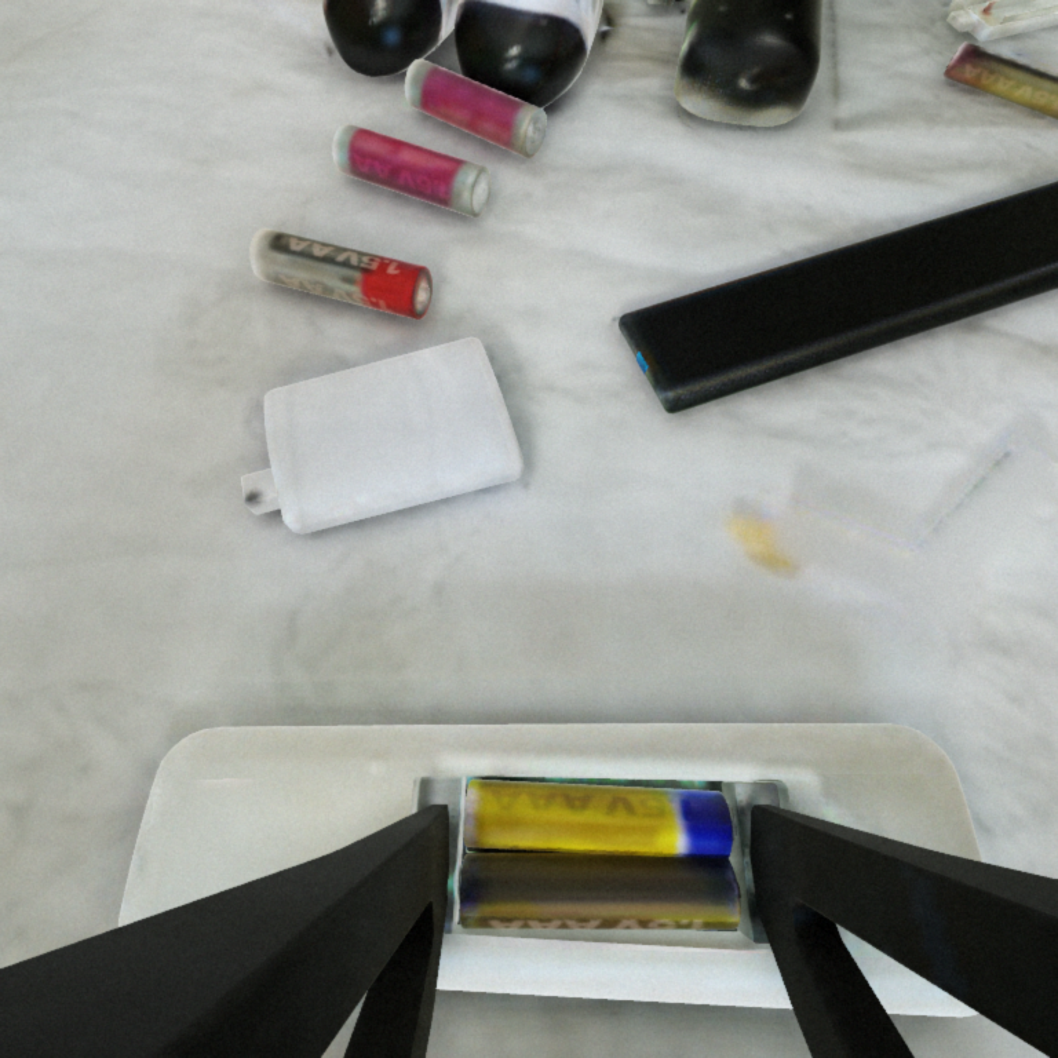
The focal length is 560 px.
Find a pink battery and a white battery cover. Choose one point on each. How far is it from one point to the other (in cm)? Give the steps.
Pink battery: at (391, 161), depth: about 17.0 cm
White battery cover: at (340, 473), depth: about 13.0 cm
Difference in the image plane: about 9.8 cm
Depth difference = 17.0 - 13.0 = 4.0 cm
Total distance = sqrt(difference in the image plane^2 + depth difference^2) = sqrt(9.8^2 + 4.0^2) = 10.6 cm
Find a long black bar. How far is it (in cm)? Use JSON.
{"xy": [858, 281], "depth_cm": 15.6}
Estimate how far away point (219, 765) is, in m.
0.094
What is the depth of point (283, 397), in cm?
13.9
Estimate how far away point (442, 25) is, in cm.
19.9
